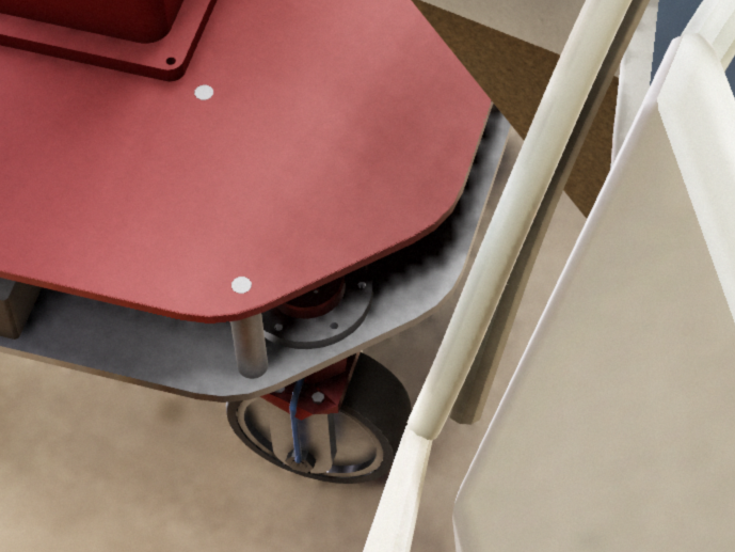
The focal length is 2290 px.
In the comparison between the surface at (10, 369) and the surface at (226, 172), the closer to the camera is the surface at (226, 172).
The depth of the surface at (446, 310) is 1.78m.
The surface at (112, 156) appears at a camera distance of 1.48m.
